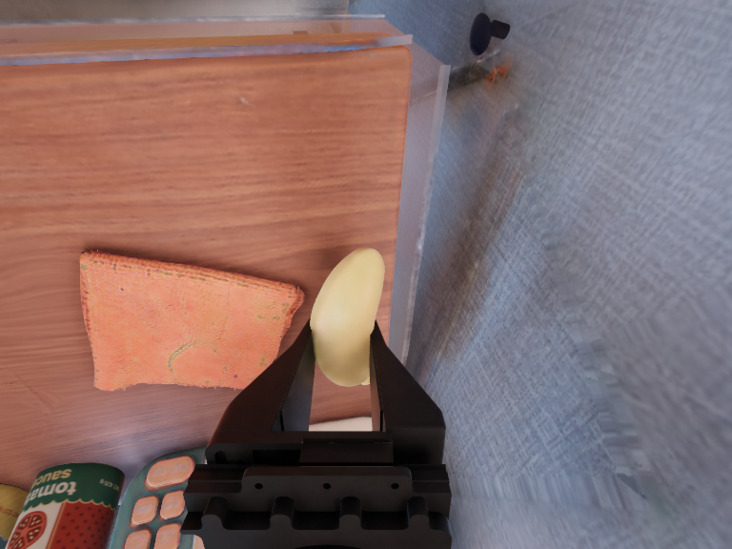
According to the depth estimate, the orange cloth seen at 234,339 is 23 cm from the camera.
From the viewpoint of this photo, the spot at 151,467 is 31 cm away.
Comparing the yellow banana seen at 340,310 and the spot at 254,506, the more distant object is the yellow banana seen at 340,310.
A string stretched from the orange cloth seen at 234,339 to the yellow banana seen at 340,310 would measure 10 cm.
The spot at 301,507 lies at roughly 11 cm from the camera.
